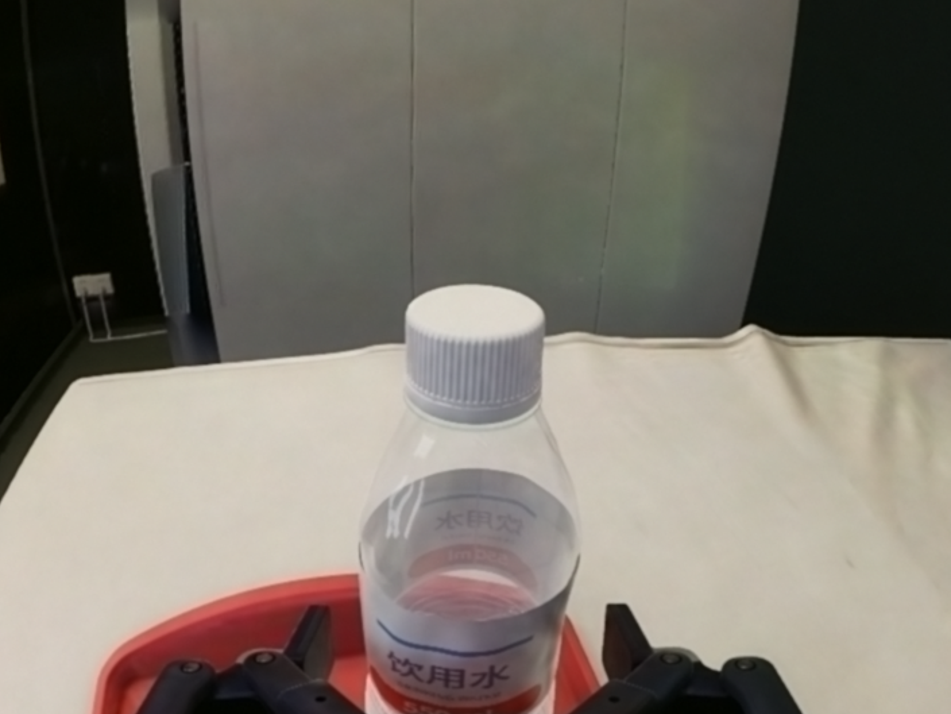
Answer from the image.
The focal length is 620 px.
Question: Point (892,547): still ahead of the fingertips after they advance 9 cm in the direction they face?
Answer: yep

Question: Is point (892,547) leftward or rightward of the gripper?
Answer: Right!

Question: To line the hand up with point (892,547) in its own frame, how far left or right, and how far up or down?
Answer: Right by 32.1 cm; down by 5.4 cm

